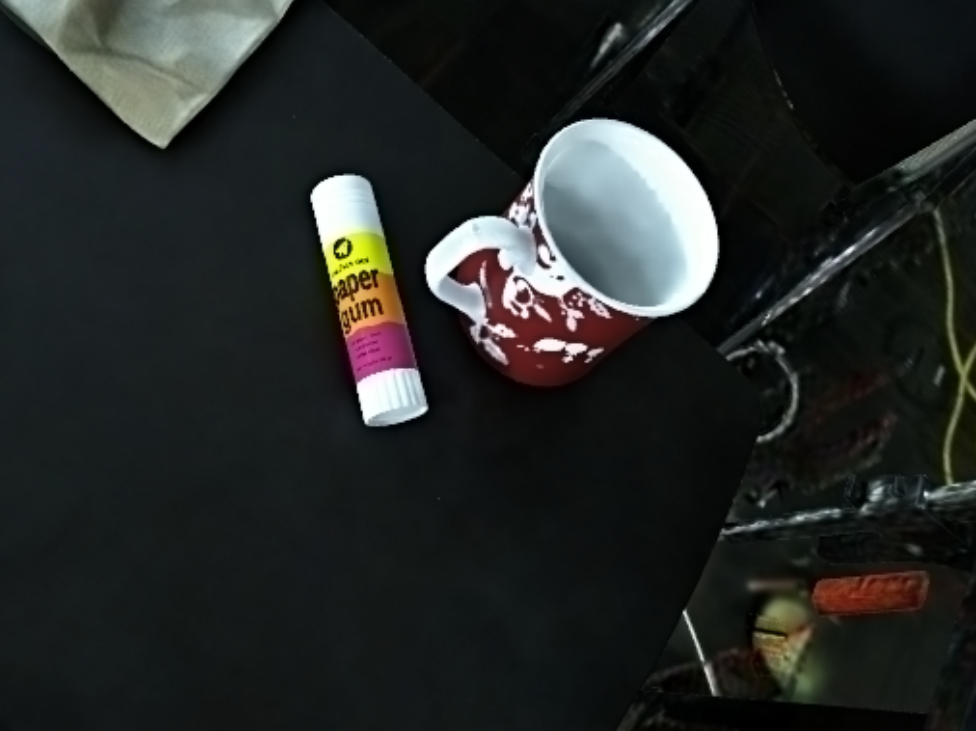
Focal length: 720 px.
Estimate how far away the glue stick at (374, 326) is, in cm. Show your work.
Real span ≈ 9.0 cm
Endpoints: (351, 233), (398, 422)
Span in pixels = √((398 − 351)² + (422 − 233)²) = 195 px
Depth = focal length × real span / span in pixels = 720 × 9.0 / 195 = 33.2 cm
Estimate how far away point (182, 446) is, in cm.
31.3
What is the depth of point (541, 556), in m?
0.364
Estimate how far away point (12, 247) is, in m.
0.307
